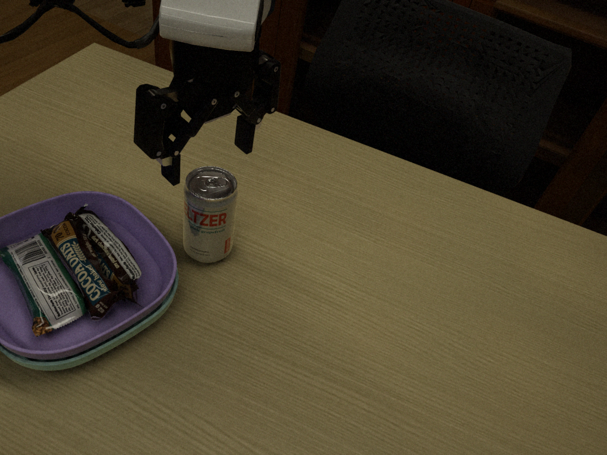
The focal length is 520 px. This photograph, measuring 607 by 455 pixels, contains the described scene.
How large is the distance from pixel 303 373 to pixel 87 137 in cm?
45.3

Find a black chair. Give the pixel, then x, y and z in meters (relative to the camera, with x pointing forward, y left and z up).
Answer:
(498, 176), at (0.967, -0.362, 0.095)

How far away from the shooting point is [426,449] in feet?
1.634

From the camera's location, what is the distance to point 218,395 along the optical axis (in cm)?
50.0

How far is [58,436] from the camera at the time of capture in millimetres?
450

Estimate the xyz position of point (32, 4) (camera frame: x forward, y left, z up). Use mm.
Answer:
(387, 201, 166)

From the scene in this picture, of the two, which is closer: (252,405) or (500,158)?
(252,405)

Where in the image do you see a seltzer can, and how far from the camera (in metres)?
[201,204], 0.536 metres

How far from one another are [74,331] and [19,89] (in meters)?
0.463

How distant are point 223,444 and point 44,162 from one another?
43.9 cm

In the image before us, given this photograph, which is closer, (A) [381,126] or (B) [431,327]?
(B) [431,327]

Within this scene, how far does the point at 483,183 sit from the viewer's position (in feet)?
3.319

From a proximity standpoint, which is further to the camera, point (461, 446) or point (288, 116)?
point (288, 116)

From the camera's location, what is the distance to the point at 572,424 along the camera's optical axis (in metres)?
0.543

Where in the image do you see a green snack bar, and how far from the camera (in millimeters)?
[42,280], 497 millimeters

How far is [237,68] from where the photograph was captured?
42.1 cm

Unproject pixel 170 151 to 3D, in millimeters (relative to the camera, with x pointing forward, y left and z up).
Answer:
(462, 118, 67)

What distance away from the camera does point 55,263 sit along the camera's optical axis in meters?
0.514

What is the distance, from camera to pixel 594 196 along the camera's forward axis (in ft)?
4.344

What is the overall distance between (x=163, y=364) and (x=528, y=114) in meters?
0.737
